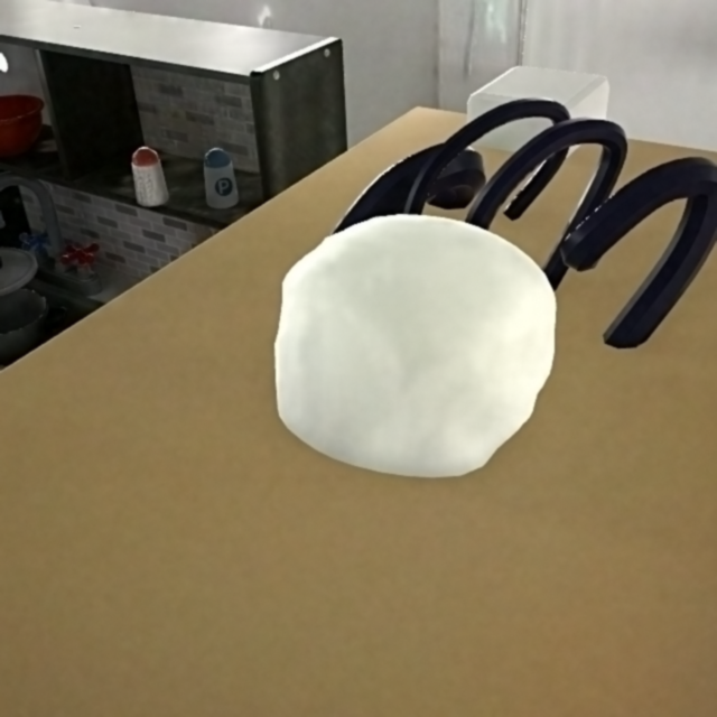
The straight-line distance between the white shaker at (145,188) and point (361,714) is 85.2cm.
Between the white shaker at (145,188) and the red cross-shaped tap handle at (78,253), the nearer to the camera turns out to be the white shaker.
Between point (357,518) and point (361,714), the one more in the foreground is point (361,714).
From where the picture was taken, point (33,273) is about 108.4cm away.
